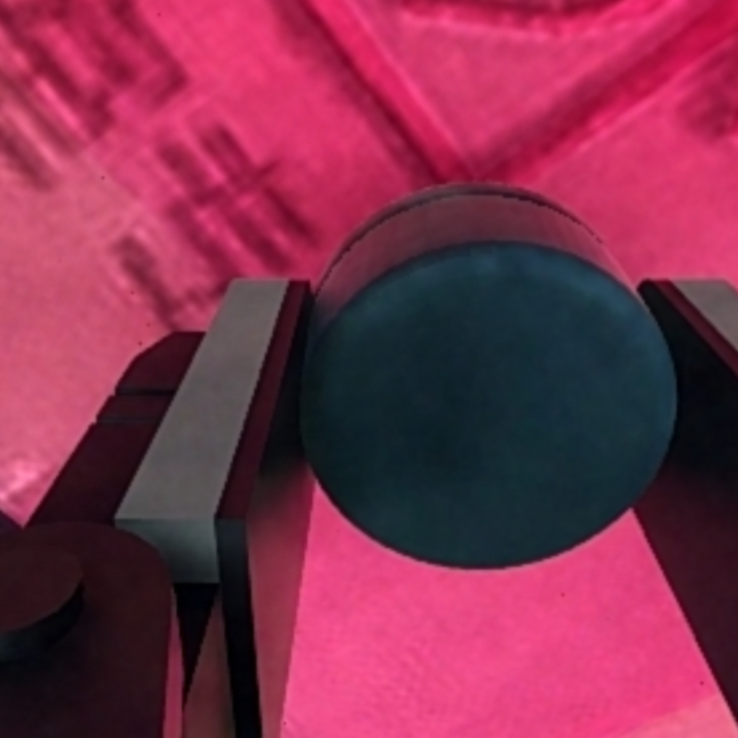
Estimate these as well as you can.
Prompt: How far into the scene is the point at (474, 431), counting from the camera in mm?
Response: I'd estimate 65 millimeters.

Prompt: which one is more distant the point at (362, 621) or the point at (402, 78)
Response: The point at (362, 621), I'd say.

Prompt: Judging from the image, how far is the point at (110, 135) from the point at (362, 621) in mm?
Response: Best guess: 83 millimeters.

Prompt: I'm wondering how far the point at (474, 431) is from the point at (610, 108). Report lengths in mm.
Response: That's roughly 51 millimeters.

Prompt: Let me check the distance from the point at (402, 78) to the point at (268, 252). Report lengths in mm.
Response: The distance is about 28 millimeters.

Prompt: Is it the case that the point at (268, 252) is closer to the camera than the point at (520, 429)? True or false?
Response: False.

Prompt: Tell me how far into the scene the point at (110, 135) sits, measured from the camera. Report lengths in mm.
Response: Its depth is about 97 millimeters.

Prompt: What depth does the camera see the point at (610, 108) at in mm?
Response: Looks like 94 millimeters.

